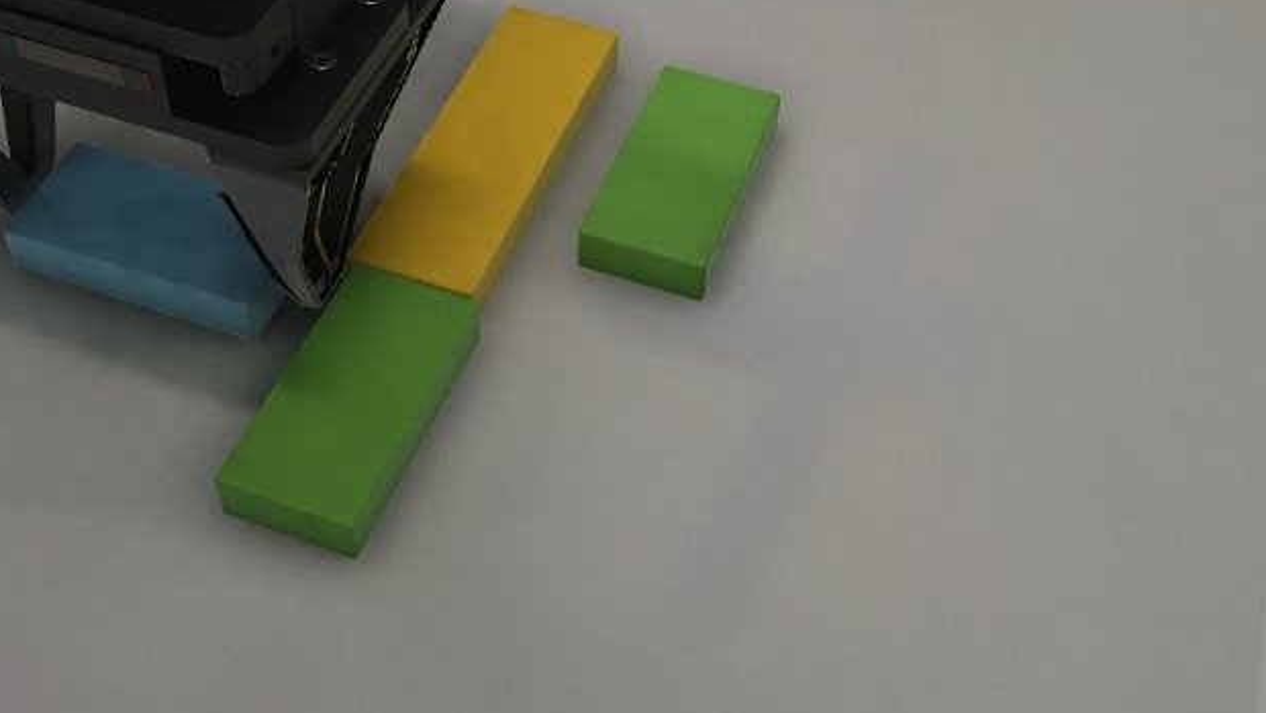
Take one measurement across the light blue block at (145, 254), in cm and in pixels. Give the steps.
True span ≈ 3.3 cm
Edges: (131, 302), (173, 170)
Span in pixels = √((173 − 131)² + (302 − 170)²) = 139 px
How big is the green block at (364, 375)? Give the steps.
True span ≈ 6.3 cm
Edges: (277, 533), (416, 284)
Span in pixels = √((416 − 277)² + (533 − 284)²) = 285 px
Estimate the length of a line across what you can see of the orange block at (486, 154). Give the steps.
True span ≈ 3.3 cm
Edges: (431, 124), (549, 190)
Span in pixels = √((549 − 431)² + (190 − 124)²) = 135 px
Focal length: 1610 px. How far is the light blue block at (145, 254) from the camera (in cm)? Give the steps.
Distance = focal length × true span / span in pixels = 1610 × 3.3 / 139 = 38.2 cm
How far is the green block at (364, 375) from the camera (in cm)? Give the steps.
Distance = focal length × true span / span in pixels = 1610 × 6.3 / 285 = 35.6 cm
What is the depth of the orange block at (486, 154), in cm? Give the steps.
Distance = focal length × true span / span in pixels = 1610 × 3.3 / 135 = 39.4 cm
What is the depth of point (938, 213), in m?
0.39
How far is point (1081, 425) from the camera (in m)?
0.35
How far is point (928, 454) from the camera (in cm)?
34.4
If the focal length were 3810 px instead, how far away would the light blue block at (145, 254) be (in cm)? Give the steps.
Distance = focal length × true span / span in pixels = 3810 × 3.3 / 139 = 90.5 cm
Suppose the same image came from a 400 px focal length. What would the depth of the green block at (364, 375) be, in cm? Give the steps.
Distance = focal length × true span / span in pixels = 400 × 6.3 / 285 = 8.8 cm
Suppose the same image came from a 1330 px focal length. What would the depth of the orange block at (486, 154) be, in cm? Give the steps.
Distance = focal length × true span / span in pixels = 1330 × 3.3 / 135 = 32.5 cm
